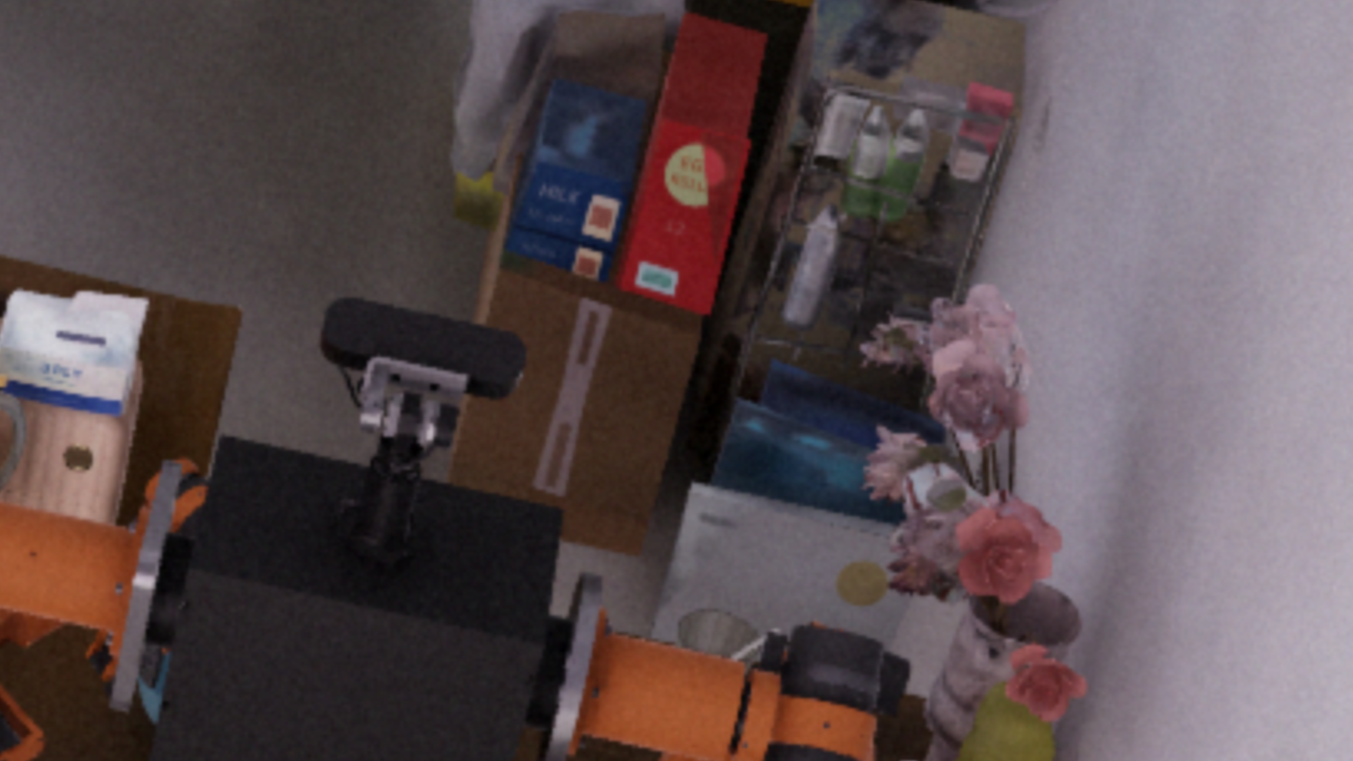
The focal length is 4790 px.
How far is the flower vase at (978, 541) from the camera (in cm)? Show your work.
True size ≈ 14.7 cm
Edge pixels: (900, 557), (1054, 527)
Size in the image = √((1054 − 900)² + (557 − 527)²) = 157 px
Distance from the camera = focal length × true size / size in the image = 4790 × 14.7 / 157 = 448.5 cm
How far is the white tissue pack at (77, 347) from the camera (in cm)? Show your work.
True size ≈ 13.4 cm
Edge pixels: (0, 333), (134, 359)
Size in the image = √((134 − 0)² + (359 − 333)²) = 136 px
Distance from the camera = focal length × true size / size in the image = 4790 × 13.4 / 136 = 472.0 cm
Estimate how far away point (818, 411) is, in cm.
612.0
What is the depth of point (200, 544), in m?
3.642
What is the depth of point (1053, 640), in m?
4.738
